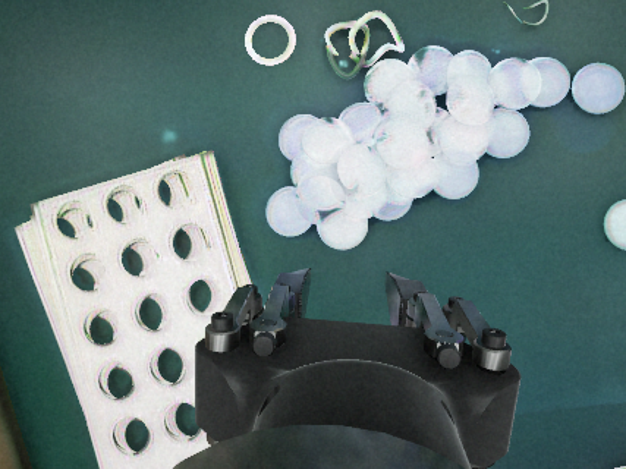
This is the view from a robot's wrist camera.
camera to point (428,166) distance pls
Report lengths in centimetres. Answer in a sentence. Seen from the camera, point (428,166) lies at a depth of 27.3 cm.
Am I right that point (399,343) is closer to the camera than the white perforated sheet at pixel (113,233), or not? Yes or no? Yes
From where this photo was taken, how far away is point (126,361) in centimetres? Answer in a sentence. Relative to the camera, point (126,361) sits at a depth of 28.2 cm.
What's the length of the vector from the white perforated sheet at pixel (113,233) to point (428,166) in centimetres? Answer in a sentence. The white perforated sheet at pixel (113,233) and point (428,166) sit about 20.4 cm from each other.
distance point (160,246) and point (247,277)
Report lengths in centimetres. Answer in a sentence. The distance from point (160,246) to point (247,277) is 5.9 cm.
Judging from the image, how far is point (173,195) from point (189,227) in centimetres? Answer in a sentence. In the real scene, point (173,195) and point (189,227) are separated by 2.4 cm, point to point.
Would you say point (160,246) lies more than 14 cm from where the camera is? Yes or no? Yes
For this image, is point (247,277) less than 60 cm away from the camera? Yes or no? Yes
